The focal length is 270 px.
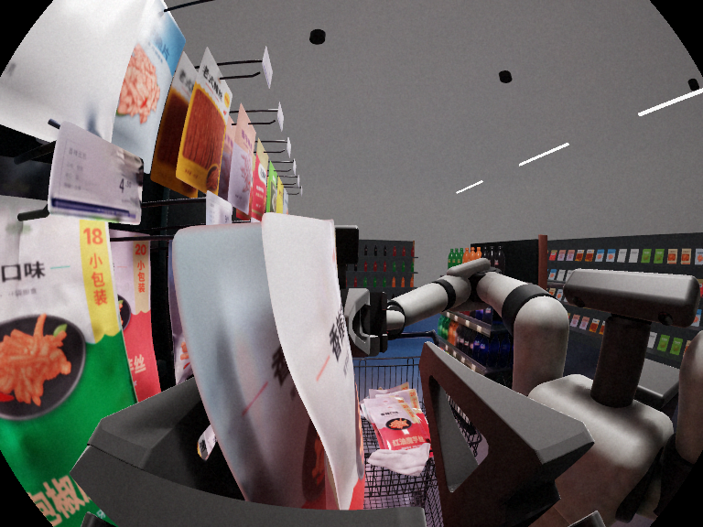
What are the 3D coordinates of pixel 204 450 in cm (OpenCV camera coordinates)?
(-28.8, 36.6, 39.5)

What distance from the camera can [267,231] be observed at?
0.06 m

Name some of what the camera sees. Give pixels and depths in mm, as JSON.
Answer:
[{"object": "black wire shopping cart", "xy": [416, 497], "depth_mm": 1060}, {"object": "snack bag", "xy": [203, 151], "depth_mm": 357}, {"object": "price tag", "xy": [78, 187], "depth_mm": 80}, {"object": "lilac bag", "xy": [242, 181], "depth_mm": 552}]

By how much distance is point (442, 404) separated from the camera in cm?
9.3

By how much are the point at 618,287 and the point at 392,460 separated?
0.56 m

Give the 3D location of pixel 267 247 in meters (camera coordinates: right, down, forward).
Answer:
(-0.020, -0.004, 0.063)

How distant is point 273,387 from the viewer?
8.3 cm

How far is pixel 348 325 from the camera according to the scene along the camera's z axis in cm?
19.4

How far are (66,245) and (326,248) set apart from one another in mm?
177

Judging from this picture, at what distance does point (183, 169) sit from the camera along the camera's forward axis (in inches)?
12.68

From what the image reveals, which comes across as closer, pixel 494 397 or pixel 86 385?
pixel 494 397

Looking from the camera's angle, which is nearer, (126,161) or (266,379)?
(266,379)

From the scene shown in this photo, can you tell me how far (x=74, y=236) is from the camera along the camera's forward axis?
11.8cm

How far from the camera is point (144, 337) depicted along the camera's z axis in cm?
31.2

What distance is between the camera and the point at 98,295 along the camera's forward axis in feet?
0.44

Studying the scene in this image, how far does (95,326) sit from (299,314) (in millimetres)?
171

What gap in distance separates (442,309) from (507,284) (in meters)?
0.13

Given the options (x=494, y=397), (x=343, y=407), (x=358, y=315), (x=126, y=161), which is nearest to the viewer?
(x=494, y=397)
